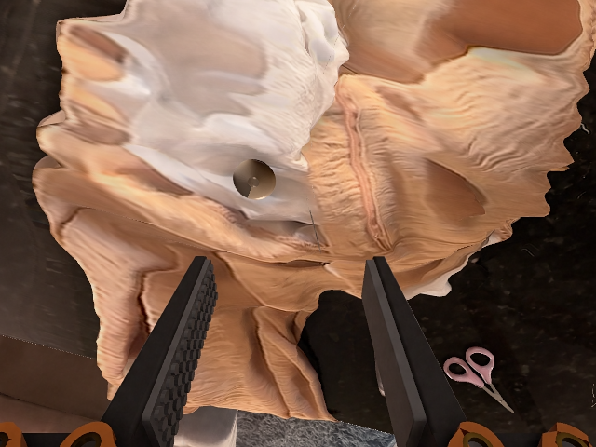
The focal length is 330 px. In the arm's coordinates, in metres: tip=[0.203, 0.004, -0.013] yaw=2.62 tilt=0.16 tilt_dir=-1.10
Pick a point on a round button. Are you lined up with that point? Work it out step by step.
Round button: at (251, 174)
Going straight down, the gripper lands at: (305, 216)
Gap right in the image ≈ -0.026 m
Gap up in the image ≈ 0.029 m
Image right, in the arm's axes = (cos(yaw), sin(yaw)) = (cos(2.62), sin(2.62)) = (-0.867, 0.498)
Image up, in the arm's axes = (-sin(yaw), cos(yaw)) = (-0.498, -0.867)
Move = gap right × image right + gap up × image up = -0.026 × (-0.867, 0.498) + 0.029 × (-0.498, -0.867) = (0.008, -0.038) m
New position = tip + move = (0.203, 0.004) + (0.008, -0.038) = (0.211, -0.034) m
Distance to move = √(0.008² + (-0.038)²) = 0.039 m
Lined up (within 0.02 m)? 0.039 ≥ 0.02, so no
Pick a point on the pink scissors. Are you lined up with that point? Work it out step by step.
Pink scissors: at (486, 374)
Going straight down, the gripper lands at: (305, 216)
Gap right in the image ≈ 0.156 m
Gap up in the image ≈ -0.167 m
Image right, in the arm's axes = (cos(yaw), sin(yaw)) = (cos(2.62), sin(2.62)) = (-0.867, 0.498)
Image up, in the arm's axes = (-sin(yaw), cos(yaw)) = (-0.498, -0.867)
Move = gap right × image right + gap up × image up = 0.156 × (-0.867, 0.498) + (-0.167) × (-0.498, -0.867) = (-0.052, 0.222) m
New position = tip + move = (0.203, 0.004) + (-0.052, 0.222) = (0.151, 0.226) m
Distance to move = √((-0.052)² + 0.222²) = 0.228 m
Lined up (within 0.02 m)? 0.228 ≥ 0.02, so no
